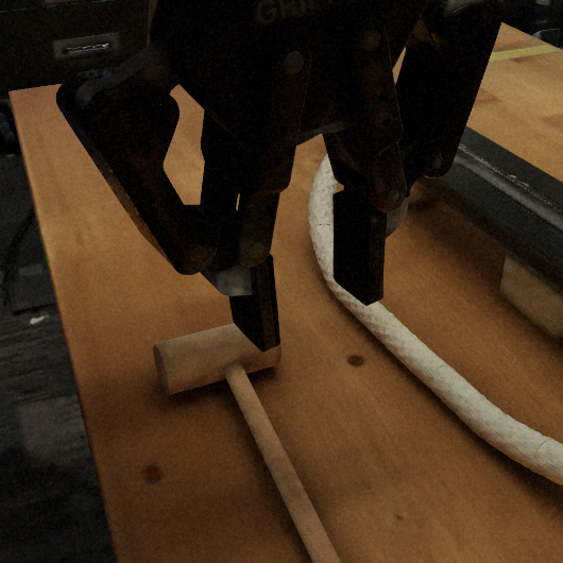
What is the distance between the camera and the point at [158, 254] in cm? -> 52.0cm
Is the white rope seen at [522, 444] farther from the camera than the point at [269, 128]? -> yes
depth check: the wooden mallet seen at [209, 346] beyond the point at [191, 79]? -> yes
